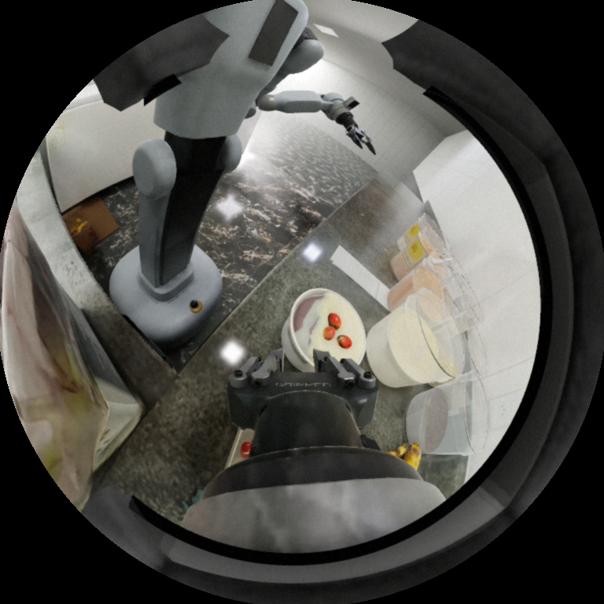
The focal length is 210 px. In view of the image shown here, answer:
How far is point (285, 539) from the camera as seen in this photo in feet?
0.052

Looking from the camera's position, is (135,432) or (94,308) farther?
(94,308)

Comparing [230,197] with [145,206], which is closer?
[145,206]

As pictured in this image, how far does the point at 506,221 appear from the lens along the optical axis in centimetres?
58.9

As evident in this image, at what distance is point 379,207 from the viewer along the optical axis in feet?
3.012

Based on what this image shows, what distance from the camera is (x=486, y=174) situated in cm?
93.6

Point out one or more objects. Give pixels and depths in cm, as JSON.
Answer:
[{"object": "white paper strip", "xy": [340, 261], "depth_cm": 50.8}]

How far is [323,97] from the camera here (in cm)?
55.3

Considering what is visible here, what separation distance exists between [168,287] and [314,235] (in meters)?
0.647

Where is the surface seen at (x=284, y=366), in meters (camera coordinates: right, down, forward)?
(-0.027, 0.099, 0.312)

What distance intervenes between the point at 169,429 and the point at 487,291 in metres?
0.934

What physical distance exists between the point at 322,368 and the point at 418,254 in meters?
0.535

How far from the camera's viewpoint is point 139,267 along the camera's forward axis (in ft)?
2.372

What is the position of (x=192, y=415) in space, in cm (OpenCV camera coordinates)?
(-13.9, 14.4, 21.5)

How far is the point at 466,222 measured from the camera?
3.065ft

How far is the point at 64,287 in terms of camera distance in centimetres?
17.5

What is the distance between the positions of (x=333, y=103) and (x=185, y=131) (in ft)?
2.054

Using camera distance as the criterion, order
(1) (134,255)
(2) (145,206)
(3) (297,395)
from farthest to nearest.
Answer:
(1) (134,255)
(2) (145,206)
(3) (297,395)
